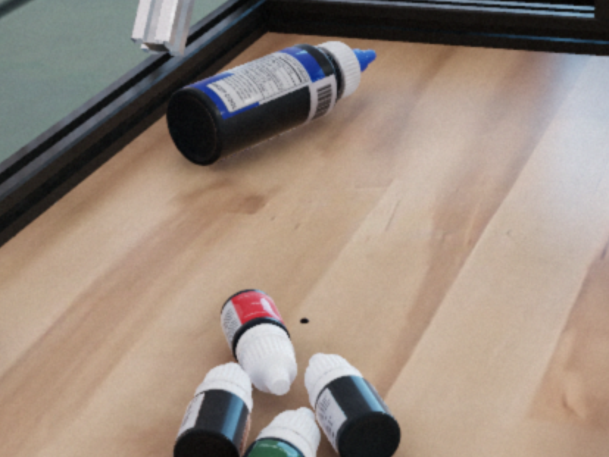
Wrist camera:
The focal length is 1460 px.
> Please compare the blue food coloring bottle near column 222, row 122 and the small dark bottle near column 349, row 413 and say which is nearer to the camera.
The small dark bottle, I think.
> Please compare the spot at column 493, row 373 and the spot at column 247, row 118 and say which is nearer to the camera.
The spot at column 493, row 373, I think.
> Please compare the spot at column 477, row 299 and the spot at column 125, row 194 and say which is nearer to the camera.
The spot at column 477, row 299, I think.
